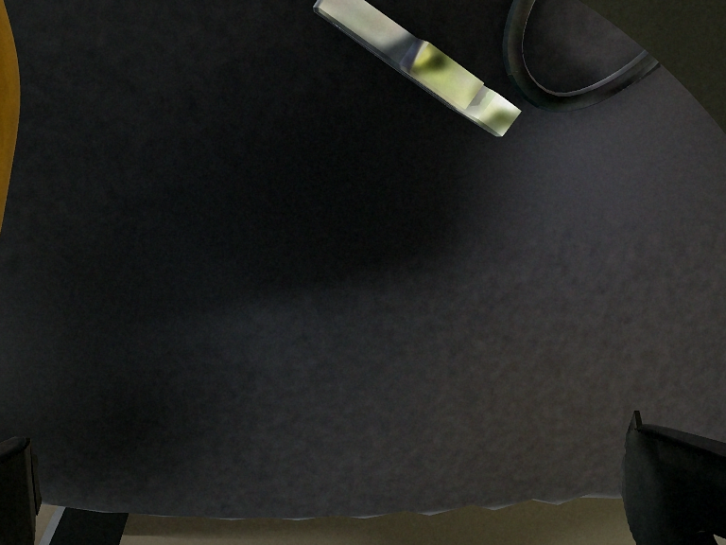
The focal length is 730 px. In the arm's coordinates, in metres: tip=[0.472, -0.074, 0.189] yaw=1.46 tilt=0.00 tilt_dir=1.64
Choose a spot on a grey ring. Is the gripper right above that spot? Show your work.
Grey ring: at (554, 99)
Spot straight below the gripper: (298, 184)
Error right in the image: about 0.103 m
Error up in the image: about 0.036 m
Image right, in the arm's axes = (cos(yaw), sin(yaw)) = (cos(1.46), sin(1.46)) = (0.111, 0.994)
Image up, in the arm's axes = (-sin(yaw), cos(yaw)) = (-0.994, 0.111)
Move = error right * image right + error up * image up = 0.103 * (0.111, 0.994) + 0.036 * (-0.994, 0.111) = (-0.024, 0.106) m
New position = tip + move = (0.472, -0.074) + (-0.024, 0.106) = (0.448, 0.032) m
Distance to move = sqrt((-0.024)^2 + 0.106^2) = 0.109 m
Lined up (within 0.02 m)? 0.109 >= 0.02, so no
